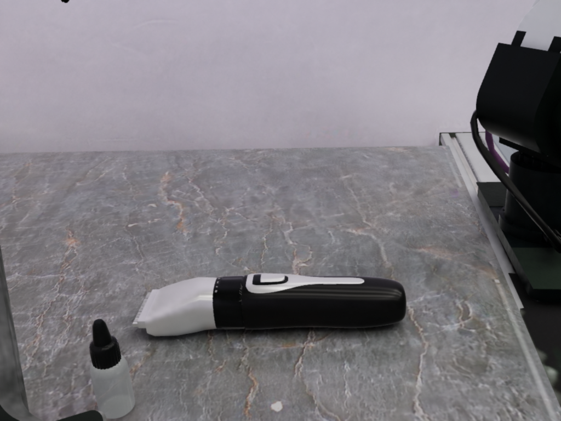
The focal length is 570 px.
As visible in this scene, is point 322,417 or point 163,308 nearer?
point 322,417

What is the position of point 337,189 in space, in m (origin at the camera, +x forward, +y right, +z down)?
(0.602, 0.060, -0.022)

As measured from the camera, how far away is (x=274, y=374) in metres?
0.341

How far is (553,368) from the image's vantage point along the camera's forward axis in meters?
0.334

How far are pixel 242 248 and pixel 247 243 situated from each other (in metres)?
0.011

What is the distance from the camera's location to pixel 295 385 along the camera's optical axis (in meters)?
0.331

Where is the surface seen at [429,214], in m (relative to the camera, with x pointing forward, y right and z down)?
(0.534, 0.140, 0.003)

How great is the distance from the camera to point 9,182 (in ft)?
2.238

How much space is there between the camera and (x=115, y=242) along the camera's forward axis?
20.37 inches

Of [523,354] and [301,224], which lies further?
[301,224]

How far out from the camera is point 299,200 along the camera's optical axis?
0.582 metres

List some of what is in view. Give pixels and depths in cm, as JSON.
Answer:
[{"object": "small translucent bottle", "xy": [118, 385], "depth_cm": 30.6}]

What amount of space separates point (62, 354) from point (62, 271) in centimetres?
11.8

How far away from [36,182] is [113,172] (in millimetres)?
89

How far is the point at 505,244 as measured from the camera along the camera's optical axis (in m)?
0.462

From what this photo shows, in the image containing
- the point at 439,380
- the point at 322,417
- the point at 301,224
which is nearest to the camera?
the point at 322,417

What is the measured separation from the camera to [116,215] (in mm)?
574

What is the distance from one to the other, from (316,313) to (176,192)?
0.304 metres
